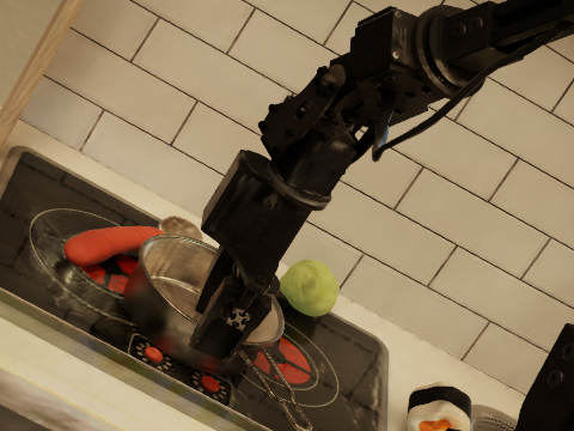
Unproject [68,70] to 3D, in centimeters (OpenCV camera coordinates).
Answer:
(-14.1, -9.4, 126.6)

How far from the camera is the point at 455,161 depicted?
4.194 feet

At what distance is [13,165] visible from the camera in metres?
1.22

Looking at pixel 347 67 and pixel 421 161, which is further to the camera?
pixel 421 161

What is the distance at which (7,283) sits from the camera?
1.10 metres

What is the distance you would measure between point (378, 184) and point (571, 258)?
13.8 centimetres

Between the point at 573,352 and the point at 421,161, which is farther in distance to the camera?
the point at 421,161

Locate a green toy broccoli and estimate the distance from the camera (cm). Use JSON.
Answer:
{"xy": [322, 289], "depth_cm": 125.3}

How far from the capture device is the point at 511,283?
1315 millimetres

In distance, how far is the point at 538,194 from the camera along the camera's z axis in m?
1.28

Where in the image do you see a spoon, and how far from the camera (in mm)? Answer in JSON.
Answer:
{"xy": [78, 253], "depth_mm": 1153}

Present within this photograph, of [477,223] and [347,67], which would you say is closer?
[347,67]

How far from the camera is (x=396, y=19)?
3.213 ft

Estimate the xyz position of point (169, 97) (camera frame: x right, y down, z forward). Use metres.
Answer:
(-0.076, -0.076, 1.270)

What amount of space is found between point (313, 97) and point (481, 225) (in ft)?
0.94

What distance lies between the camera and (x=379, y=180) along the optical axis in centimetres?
128.7

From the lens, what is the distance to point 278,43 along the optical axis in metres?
1.25

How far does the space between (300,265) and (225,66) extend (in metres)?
0.14

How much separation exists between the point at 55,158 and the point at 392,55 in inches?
14.11
